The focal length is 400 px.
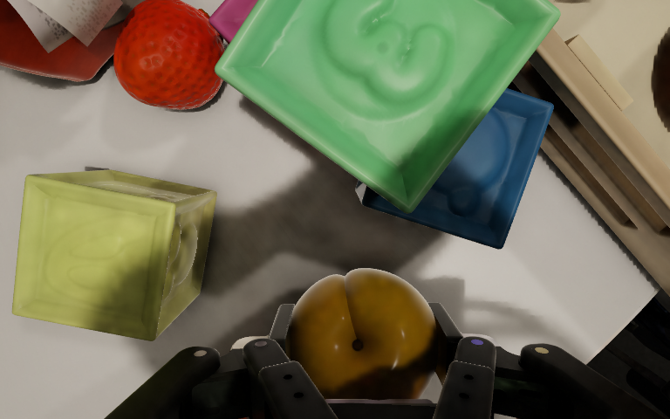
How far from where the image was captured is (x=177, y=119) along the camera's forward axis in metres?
0.19

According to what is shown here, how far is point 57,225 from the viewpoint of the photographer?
14.8cm

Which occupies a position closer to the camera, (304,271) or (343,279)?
(343,279)

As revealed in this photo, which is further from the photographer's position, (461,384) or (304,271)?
(304,271)

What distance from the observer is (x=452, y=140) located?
0.293 ft

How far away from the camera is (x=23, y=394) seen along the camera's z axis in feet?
0.69

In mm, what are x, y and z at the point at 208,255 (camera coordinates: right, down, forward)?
(-63, 23, 202)

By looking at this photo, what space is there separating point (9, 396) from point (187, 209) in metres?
0.16

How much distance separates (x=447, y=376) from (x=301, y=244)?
10.9cm

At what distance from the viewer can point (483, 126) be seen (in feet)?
0.46

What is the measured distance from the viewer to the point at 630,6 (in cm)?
18.4

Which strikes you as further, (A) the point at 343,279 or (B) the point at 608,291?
(B) the point at 608,291

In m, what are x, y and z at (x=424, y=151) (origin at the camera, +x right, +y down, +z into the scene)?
(0.020, -0.013, 0.091)

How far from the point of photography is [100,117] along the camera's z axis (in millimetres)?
194

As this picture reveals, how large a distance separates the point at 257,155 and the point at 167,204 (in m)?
0.06

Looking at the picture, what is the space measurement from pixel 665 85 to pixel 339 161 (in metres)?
0.19

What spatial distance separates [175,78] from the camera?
15.2 centimetres
